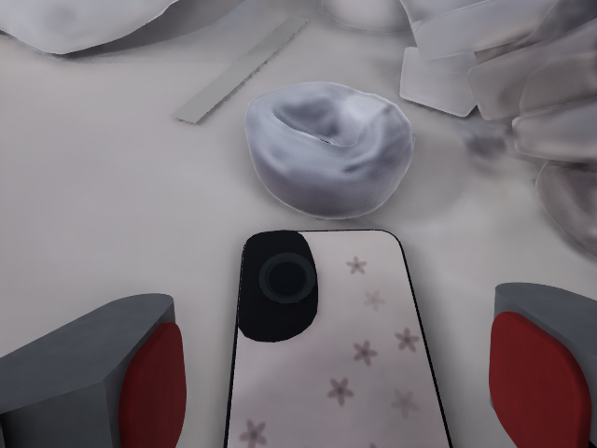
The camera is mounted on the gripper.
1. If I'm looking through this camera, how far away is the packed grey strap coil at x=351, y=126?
Around 0.180 m.
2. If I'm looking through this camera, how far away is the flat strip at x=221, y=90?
Around 0.249 m.
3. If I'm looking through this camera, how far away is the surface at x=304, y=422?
Around 0.108 m.
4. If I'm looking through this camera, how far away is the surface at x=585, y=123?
Around 0.152 m.
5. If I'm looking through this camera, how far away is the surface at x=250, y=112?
Around 0.177 m.
